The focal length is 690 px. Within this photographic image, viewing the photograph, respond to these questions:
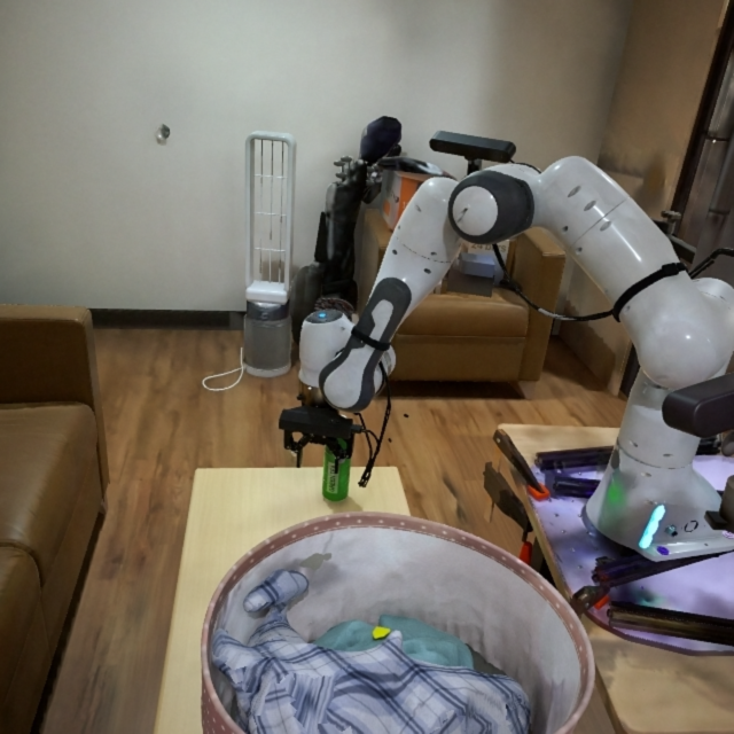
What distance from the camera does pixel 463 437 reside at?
8.924ft

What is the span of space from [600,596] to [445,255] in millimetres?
552

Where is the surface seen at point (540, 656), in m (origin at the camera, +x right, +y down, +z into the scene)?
(0.195, 0.325, 0.770)

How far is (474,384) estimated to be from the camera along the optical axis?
3.126 metres

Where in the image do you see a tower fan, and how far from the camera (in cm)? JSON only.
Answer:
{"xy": [266, 301], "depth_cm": 291.2}

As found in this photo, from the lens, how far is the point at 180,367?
3.050m

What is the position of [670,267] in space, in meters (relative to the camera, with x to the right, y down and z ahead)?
(0.393, -0.129, 0.889)

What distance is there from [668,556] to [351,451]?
0.606m

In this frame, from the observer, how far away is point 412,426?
9.074 feet

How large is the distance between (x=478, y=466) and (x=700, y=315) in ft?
5.744

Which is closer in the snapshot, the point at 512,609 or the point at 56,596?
the point at 512,609

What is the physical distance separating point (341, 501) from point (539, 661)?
34.00 inches

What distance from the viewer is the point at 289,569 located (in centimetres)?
81.6

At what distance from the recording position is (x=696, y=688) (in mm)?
871

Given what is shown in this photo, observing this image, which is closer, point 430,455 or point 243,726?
point 243,726

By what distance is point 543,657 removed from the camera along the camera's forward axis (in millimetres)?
764

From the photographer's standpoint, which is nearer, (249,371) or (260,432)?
(260,432)

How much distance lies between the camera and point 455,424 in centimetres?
280.1
